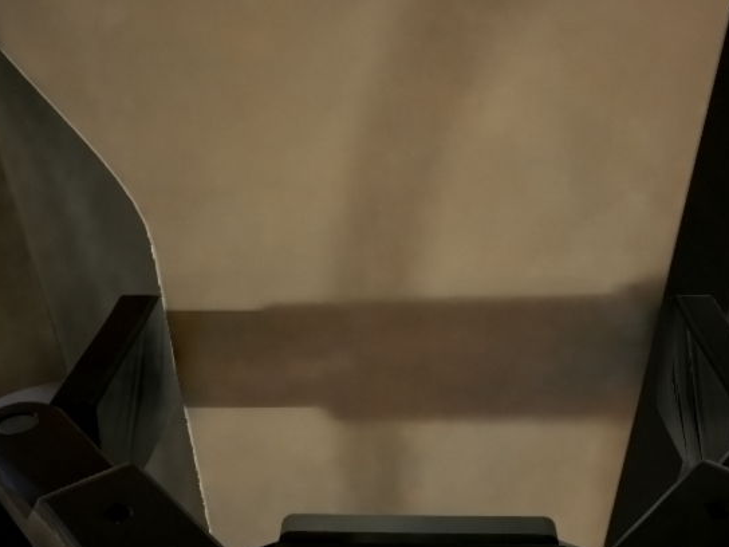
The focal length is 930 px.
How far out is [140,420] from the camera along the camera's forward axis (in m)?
0.15

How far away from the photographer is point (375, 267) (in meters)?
0.15

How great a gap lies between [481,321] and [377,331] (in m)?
0.02

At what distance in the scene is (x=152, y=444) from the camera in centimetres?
15.2

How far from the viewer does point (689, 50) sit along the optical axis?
12.6 centimetres

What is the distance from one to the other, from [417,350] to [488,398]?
0.02 metres

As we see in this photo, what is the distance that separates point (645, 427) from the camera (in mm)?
357

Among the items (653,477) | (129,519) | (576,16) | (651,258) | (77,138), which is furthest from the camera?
(653,477)

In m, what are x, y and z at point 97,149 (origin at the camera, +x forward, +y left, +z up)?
(0.134, 0.038, 0.018)

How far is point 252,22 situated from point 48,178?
0.05 m

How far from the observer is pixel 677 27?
124 mm

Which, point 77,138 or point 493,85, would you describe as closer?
point 493,85

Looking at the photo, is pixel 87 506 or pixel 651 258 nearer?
pixel 87 506

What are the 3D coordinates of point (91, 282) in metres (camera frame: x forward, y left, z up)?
(0.176, 0.051, -0.002)

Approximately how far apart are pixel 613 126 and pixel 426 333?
0.155ft

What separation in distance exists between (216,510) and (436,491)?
4.4 centimetres

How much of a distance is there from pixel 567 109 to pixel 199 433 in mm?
89

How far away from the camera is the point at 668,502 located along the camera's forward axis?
9.4cm

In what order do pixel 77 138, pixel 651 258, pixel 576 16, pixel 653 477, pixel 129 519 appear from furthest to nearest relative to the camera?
pixel 653 477, pixel 77 138, pixel 651 258, pixel 576 16, pixel 129 519

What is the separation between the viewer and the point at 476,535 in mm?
99

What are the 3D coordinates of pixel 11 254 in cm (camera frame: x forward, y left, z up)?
(14.4, 5.4, 0.3)

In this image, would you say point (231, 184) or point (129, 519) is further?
point (231, 184)

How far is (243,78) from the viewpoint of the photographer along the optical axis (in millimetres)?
127
